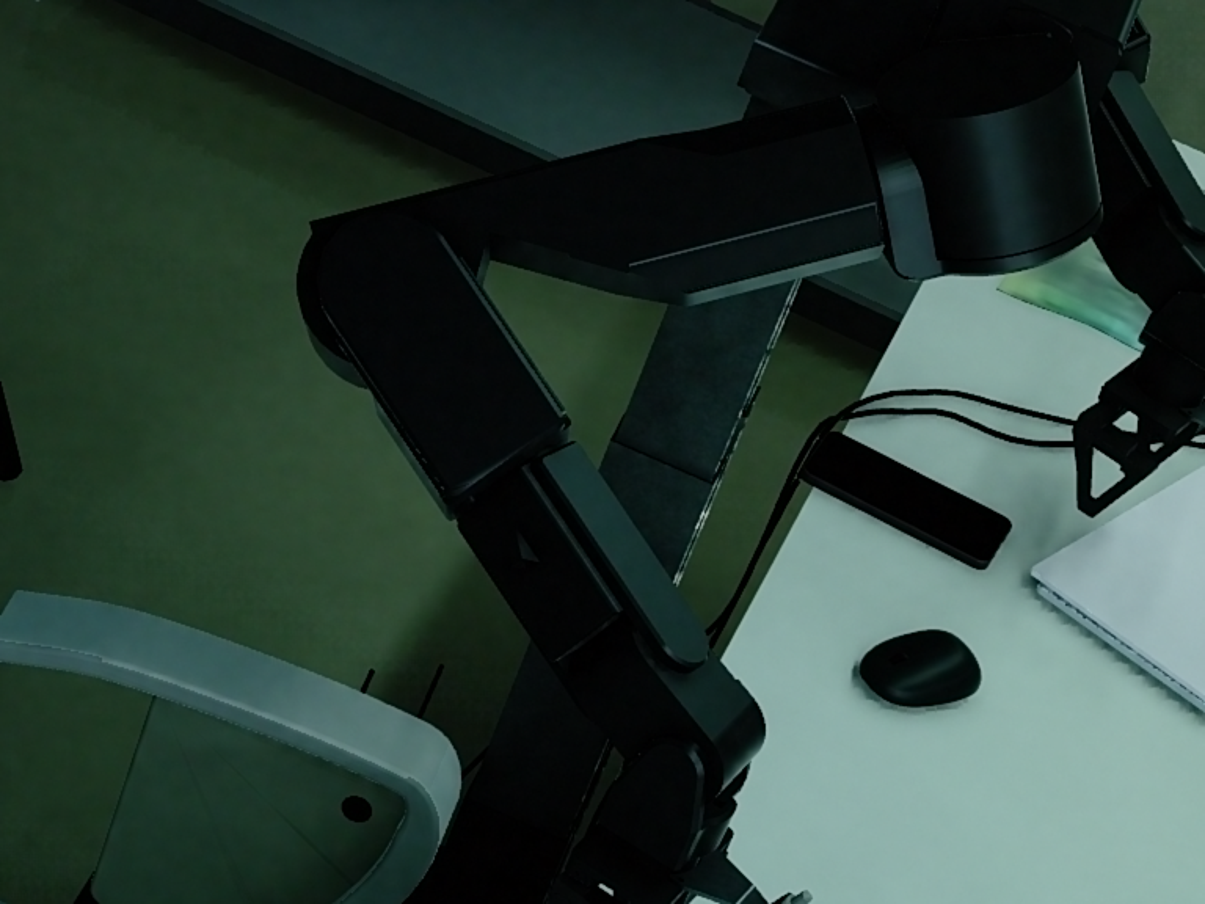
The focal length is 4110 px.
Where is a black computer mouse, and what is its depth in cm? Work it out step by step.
Pixel: (910, 674)
Endpoints: (863, 681), (975, 658)
Apparent size = √((975 - 863)² + (681 - 658)²) = 114 px
Actual size ≈ 8.6 cm
Distance = focal length · actual size / apparent size = 4110 · 8.6 / 114 = 310.1 cm
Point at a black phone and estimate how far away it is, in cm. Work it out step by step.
Pixel: (862, 466)
Endpoints: (812, 452), (999, 547)
Apparent size = √((999 - 812)² + (547 - 452)²) = 210 px
Actual size ≈ 15.9 cm
Distance = focal length · actual size / apparent size = 4110 · 15.9 / 210 = 311.2 cm
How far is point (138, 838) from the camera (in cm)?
289.5
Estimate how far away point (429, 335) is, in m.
2.33
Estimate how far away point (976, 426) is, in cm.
324.3
